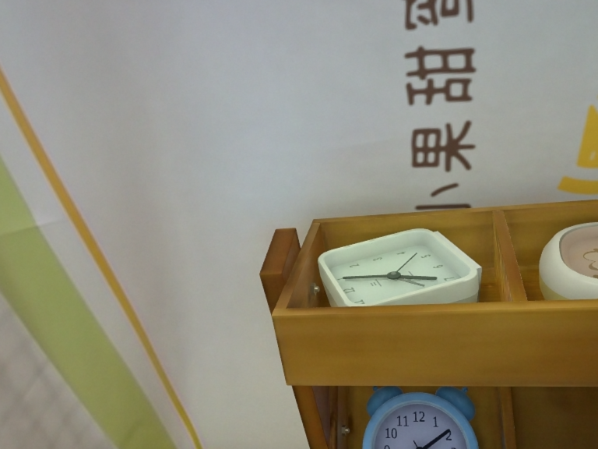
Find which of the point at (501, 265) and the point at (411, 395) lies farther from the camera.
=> The point at (411, 395).
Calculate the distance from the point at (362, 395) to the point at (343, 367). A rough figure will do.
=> 7 inches.
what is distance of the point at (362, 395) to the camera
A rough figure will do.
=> 20 inches.
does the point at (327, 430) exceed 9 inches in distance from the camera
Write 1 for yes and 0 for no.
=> 1
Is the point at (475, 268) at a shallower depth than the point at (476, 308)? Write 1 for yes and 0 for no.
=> 0
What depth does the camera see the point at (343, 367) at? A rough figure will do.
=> 13 inches.
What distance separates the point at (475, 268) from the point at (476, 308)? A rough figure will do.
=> 2 inches.
